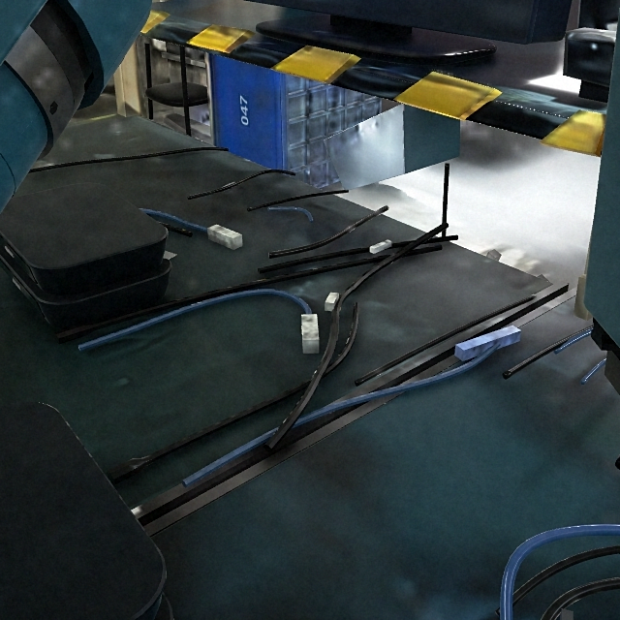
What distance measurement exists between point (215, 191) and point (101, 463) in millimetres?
413

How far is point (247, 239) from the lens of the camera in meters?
0.709

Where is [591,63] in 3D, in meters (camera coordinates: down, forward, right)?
(-0.194, 0.582, 0.222)

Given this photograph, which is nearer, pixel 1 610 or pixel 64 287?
pixel 1 610

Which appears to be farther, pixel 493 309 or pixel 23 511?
pixel 493 309

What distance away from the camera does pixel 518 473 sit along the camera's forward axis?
0.425m

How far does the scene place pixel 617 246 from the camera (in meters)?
0.122

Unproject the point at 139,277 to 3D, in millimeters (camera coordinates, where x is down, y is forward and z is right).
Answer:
(-25, 578, -133)

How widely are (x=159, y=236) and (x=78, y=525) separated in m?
0.300

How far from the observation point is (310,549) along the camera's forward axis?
377mm

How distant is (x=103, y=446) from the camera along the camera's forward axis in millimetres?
449

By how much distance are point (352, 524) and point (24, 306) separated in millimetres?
348

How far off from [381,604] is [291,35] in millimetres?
650

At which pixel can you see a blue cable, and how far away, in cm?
[308, 319], 55.5 cm

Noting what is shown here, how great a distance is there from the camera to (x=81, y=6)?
0.710 ft

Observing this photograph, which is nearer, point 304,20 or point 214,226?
point 214,226

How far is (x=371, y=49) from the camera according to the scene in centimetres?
74.0

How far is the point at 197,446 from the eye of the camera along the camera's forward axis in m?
0.448

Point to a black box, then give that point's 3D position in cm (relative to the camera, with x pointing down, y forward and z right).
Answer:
(70,222), at (-7.1, 60.0, -19.5)

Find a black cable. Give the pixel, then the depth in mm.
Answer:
(135,468), 424 mm
